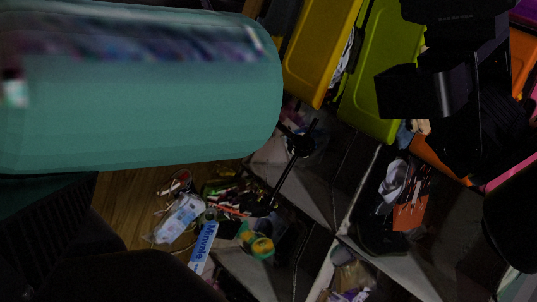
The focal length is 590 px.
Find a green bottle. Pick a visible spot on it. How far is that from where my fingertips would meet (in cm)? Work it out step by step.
Where the fingertips would meet: pixel (59, 83), depth ≈ 18.0 cm
Green bottle: pixel (31, 65), depth ≈ 14.5 cm
Ahead = object depth − fingertip depth = 14.5 − 18.0 = -3.5 cm
Right of the fingertips ≈ 0.7 cm
Down from the fingertips ≈ -0.1 cm
Total distance = √(ahead² + right² + down²) = √((-3.5)² + 0.7² + (-0.1)²) = 3.6 cm
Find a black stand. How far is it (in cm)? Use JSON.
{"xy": [307, 144], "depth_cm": 149.2}
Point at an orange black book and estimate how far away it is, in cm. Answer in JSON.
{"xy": [404, 218], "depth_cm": 147.2}
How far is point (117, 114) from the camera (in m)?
0.161
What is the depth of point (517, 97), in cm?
111.7
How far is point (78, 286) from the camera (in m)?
0.340
